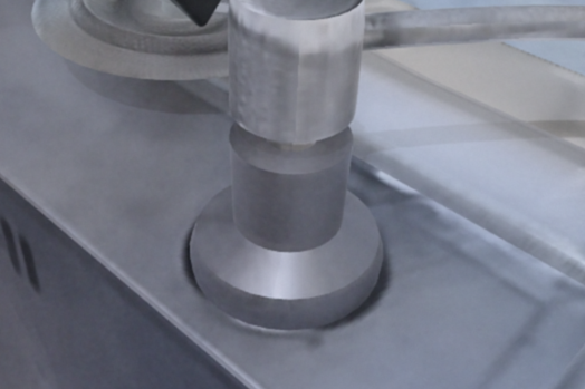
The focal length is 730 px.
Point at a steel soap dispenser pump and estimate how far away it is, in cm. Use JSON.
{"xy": [279, 225], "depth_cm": 13.9}
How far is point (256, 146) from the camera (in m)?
0.137
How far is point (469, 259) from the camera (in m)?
0.162
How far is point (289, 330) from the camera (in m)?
0.145
